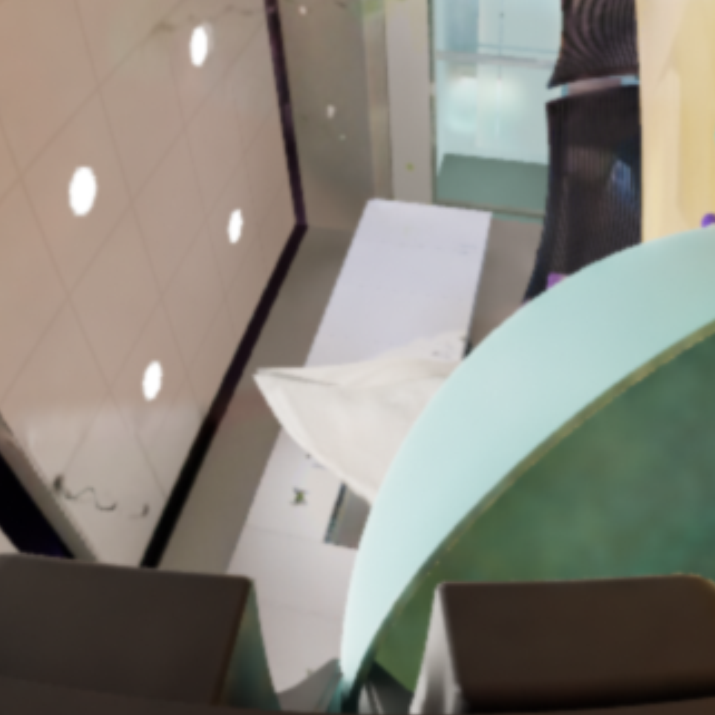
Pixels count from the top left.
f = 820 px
- From this vantage point, how far off is the spot at pixel (571,268)? Measure in centimetres.
- The spot at pixel (571,268) sits about 130.3 centimeters away.
- How far is the spot at pixel (304,709) from where the picture was taken? Measure in centimetres.
- Maybe 10.0 centimeters.
- I want to know how far the spot at pixel (671,214) is from the camera. Measure in centimetres.
- Close to 82.0 centimeters.
